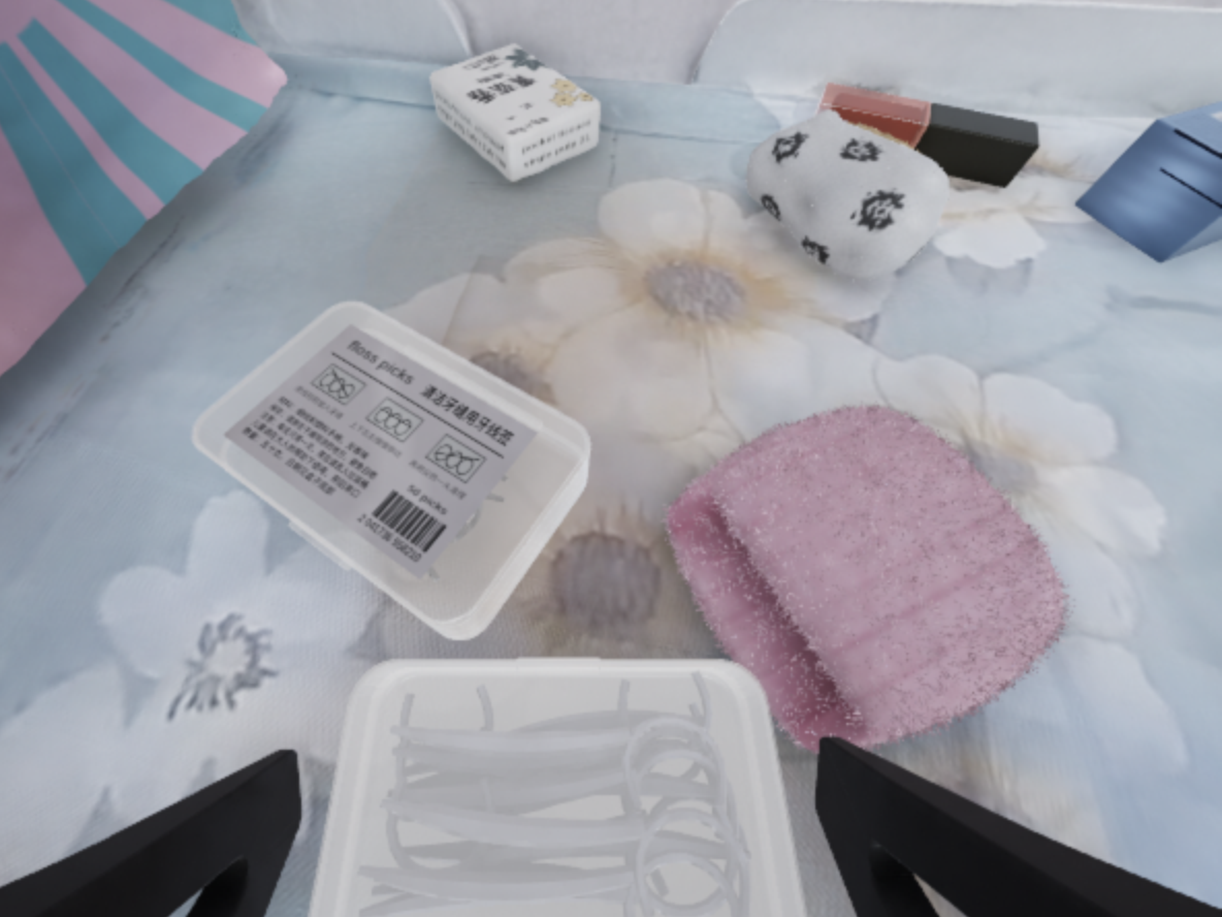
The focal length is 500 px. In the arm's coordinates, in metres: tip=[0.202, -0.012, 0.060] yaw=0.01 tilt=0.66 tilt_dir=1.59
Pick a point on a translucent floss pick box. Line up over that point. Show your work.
Translucent floss pick box: pixel (378, 407)
Where the gripper would land: (556, 775)
Error right in the image ≈ -0.045 m
Error up in the image ≈ 0.077 m
Image right, in the arm's axes = (cos(yaw), sin(yaw)) = (cos(0.01), sin(0.01)) = (1.000, 0.010)
Image up, in the arm's axes = (-sin(yaw), cos(yaw)) = (-0.010, 1.000)
Move = error right × image right + error up × image up = -0.045 × (1.000, 0.010) + 0.077 × (-0.010, 1.000) = (-0.046, 0.077) m
New position = tip + move = (0.202, -0.012) + (-0.046, 0.077) = (0.156, 0.065) m
Length of the move = √((-0.046)² + 0.077²) = 0.090 m
Lined up already (within 0.02 m)? 0.090 ≥ 0.02, so no
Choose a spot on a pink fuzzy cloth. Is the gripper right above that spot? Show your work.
Pink fuzzy cloth: pixel (828, 591)
Where the gripper would land: (556, 775)
Error right in the image ≈ 0.054 m
Error up in the image ≈ 0.030 m
Image right, in the arm's axes = (cos(yaw), sin(yaw)) = (cos(0.01), sin(0.01)) = (1.000, 0.010)
Image up, in the arm's axes = (-sin(yaw), cos(yaw)) = (-0.010, 1.000)
Move = error right × image right + error up × image up = 0.054 × (1.000, 0.010) + 0.030 × (-0.010, 1.000) = (0.054, 0.031) m
New position = tip + move = (0.202, -0.012) + (0.054, 0.031) = (0.256, 0.019) m
Length of the move = √(0.054² + 0.031²) = 0.062 m
Lined up (within 0.02 m)? 0.062 ≥ 0.02, so no
